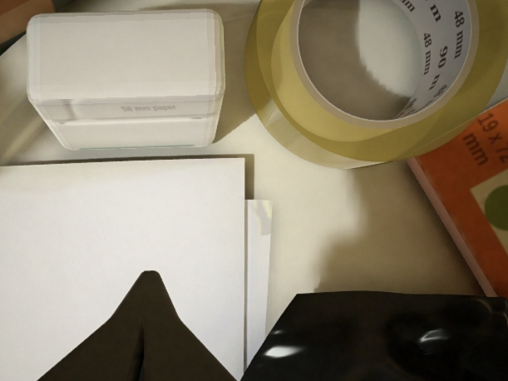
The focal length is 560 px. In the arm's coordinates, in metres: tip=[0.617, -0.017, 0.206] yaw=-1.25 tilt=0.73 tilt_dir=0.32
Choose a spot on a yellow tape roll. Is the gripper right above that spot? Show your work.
Yellow tape roll: at (458, 45)
Spot straight below the gripper: (160, 290)
Offset right in the picture ≈ 0.132 m
Offset up in the picture ≈ 0.108 m
Picture right, in the arm's axes = (cos(yaw), sin(yaw)) = (cos(-1.25), sin(-1.25)) = (0.315, -0.949)
Picture up, in the arm's axes = (-sin(yaw), cos(yaw)) = (0.949, 0.315)
Move = offset right × picture right + offset up × picture up = 0.132 × (0.315, -0.949) + 0.108 × (0.949, 0.315) = (0.144, -0.091) m
New position = tip + move = (0.617, -0.017) + (0.144, -0.091) = (0.761, -0.108) m
Length of the move = √(0.144² + (-0.091)²) = 0.170 m
Lined up (within 0.02 m)? 0.170 ≥ 0.02, so no
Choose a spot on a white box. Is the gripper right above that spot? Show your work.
White box: at (180, 93)
Spot straight below the gripper: (160, 290)
Offset right in the picture ≈ 0.009 m
Offset up in the picture ≈ 0.076 m
Picture right, in the arm's axes = (cos(yaw), sin(yaw)) = (cos(-1.25), sin(-1.25)) = (0.315, -0.949)
Picture up, in the arm's axes = (-sin(yaw), cos(yaw)) = (0.949, 0.315)
Move = offset right × picture right + offset up × picture up = 0.009 × (0.315, -0.949) + 0.076 × (0.949, 0.315) = (0.075, 0.015) m
New position = tip + move = (0.617, -0.017) + (0.075, 0.015) = (0.692, -0.002) m
Length of the move = √(0.075² + 0.015²) = 0.076 m
Lined up (within 0.02 m)? 0.076 ≥ 0.02, so no
